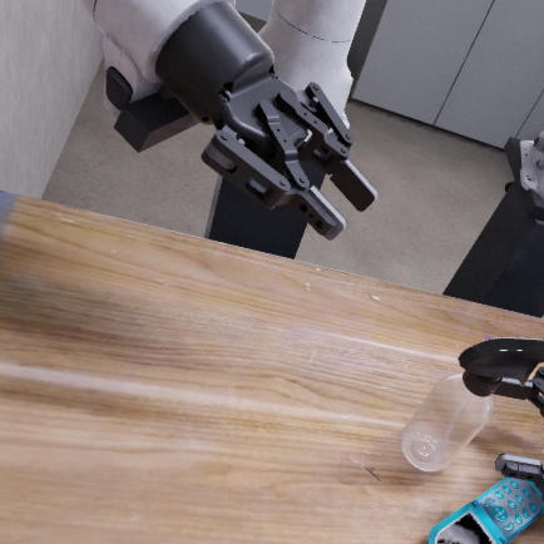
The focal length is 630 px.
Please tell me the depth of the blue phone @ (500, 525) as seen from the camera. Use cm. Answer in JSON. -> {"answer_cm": 55.3}
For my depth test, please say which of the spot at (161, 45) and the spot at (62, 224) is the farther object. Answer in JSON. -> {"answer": "spot at (62, 224)"}
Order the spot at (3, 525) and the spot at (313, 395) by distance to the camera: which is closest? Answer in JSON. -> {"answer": "spot at (3, 525)"}
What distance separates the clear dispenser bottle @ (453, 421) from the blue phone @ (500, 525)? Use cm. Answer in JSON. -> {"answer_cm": 12.4}
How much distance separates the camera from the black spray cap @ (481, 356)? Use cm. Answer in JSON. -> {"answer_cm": 49.5}
